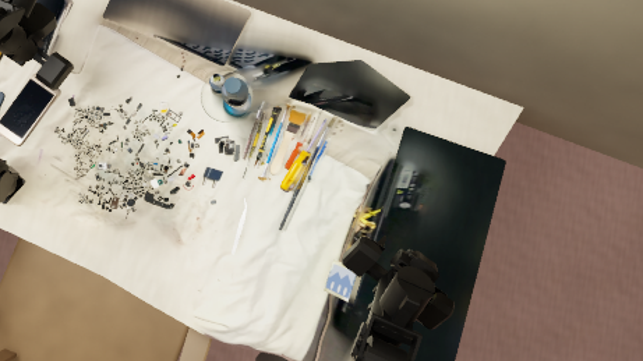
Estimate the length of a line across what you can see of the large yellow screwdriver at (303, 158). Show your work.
True span ≈ 17.3 cm
Opposite edges: (284, 190), (326, 121)
Apparent span = √((326 - 284)² + (190 - 121)²) = 81 px
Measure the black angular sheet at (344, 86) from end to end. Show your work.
True span ≈ 20.7 cm
Opposite edges: (305, 70), (397, 108)
Apparent span = √((397 - 305)² + (108 - 70)²) = 100 px
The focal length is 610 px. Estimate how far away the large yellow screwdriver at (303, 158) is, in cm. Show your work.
Depth = focal length · true span / apparent span = 610 · 17.3 / 81 = 130.3 cm
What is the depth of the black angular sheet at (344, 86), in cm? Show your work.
Depth = focal length · true span / apparent span = 610 · 20.7 / 100 = 126.3 cm
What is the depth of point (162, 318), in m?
1.55
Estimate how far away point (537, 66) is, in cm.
151.0
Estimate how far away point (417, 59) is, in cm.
179.5
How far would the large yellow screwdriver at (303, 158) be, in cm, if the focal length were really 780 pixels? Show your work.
Depth = focal length · true span / apparent span = 780 · 17.3 / 81 = 166.6 cm
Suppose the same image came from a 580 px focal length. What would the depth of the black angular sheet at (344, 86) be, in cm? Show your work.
Depth = focal length · true span / apparent span = 580 · 20.7 / 100 = 120.1 cm
